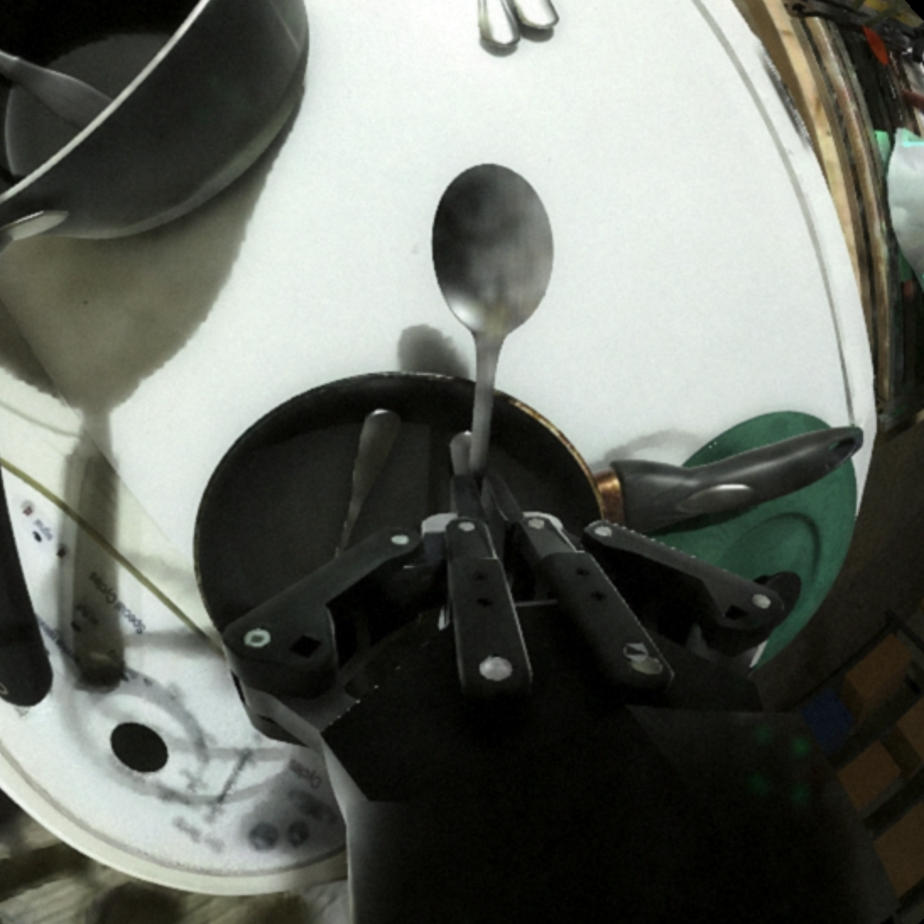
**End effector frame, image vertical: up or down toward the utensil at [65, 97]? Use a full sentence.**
In this camera frame, the fingers aim at the utensil at [65, 97] once they move up.

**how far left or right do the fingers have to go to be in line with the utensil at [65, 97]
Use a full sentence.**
The left/right gap between the gripper fingers and the utensil at [65, 97] measures 16.6 centimetres left.

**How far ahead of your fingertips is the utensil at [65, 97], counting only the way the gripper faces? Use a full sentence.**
The axial distance from the jaws to the utensil at [65, 97] is 1.6 centimetres.

